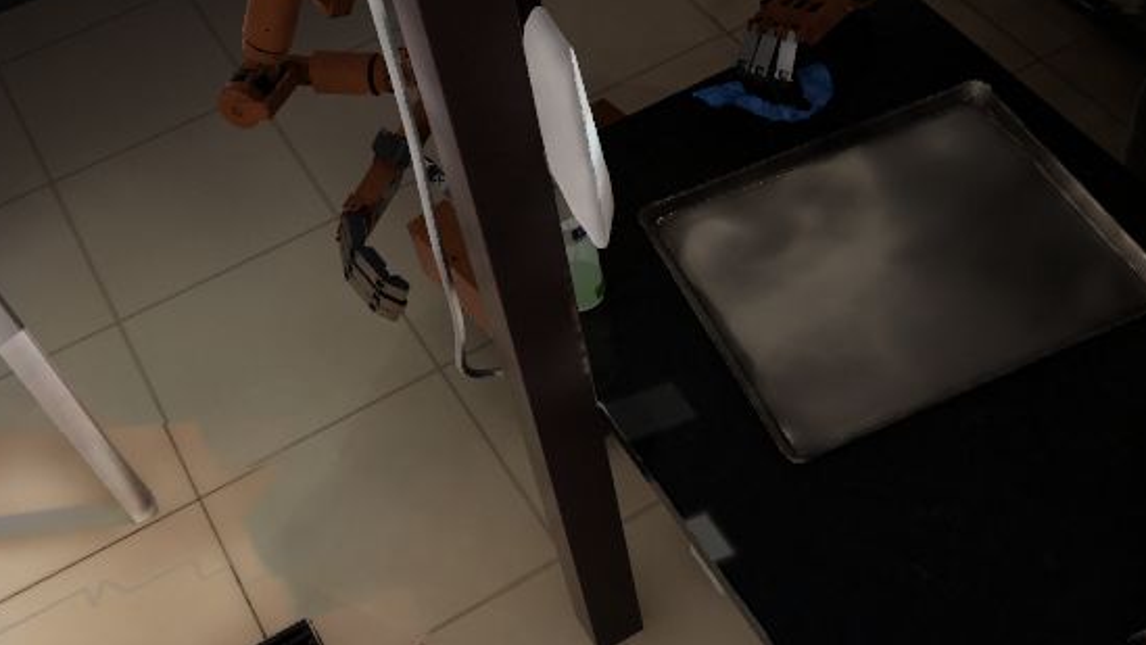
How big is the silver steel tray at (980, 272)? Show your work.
Physical span ~ 67.0 cm
Edges: (712, 339), (1077, 181)
Span in the image = sqrt((1077 - 712)**2 + (339 - 181)**2) = 398 px
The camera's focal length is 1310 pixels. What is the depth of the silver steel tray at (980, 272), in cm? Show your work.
Depth = focal length * physical span / span in the image = 1310 * 67.0 / 398 = 220.5 cm
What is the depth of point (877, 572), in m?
1.793
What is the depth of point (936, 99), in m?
2.298
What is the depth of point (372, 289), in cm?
202.1
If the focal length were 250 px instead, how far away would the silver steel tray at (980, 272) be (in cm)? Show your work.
Depth = focal length * physical span / span in the image = 250 * 67.0 / 398 = 42.1 cm
